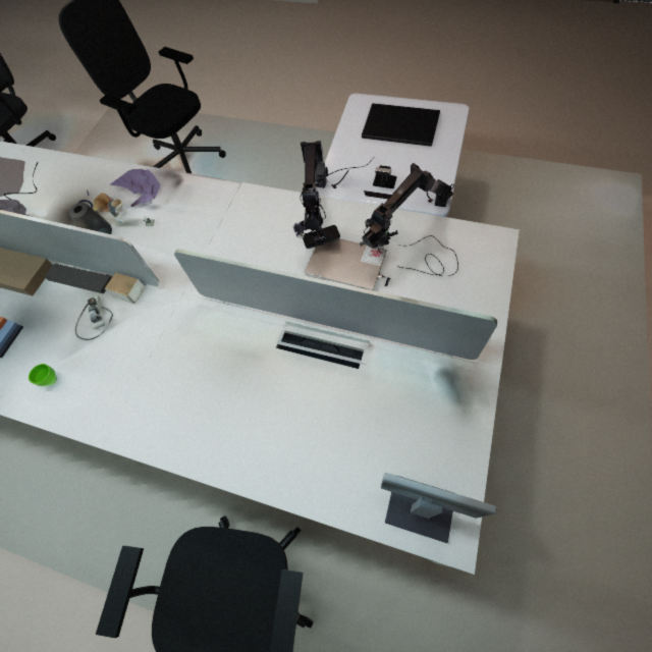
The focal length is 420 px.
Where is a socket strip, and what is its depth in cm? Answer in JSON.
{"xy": [94, 308], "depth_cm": 184.5}
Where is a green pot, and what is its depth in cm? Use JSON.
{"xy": [39, 373], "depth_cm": 174.1}
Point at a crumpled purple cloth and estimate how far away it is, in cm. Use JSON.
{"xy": [146, 184], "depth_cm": 224.0}
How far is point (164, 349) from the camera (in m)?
1.786
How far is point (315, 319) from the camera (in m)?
1.731
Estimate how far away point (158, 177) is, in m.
2.276
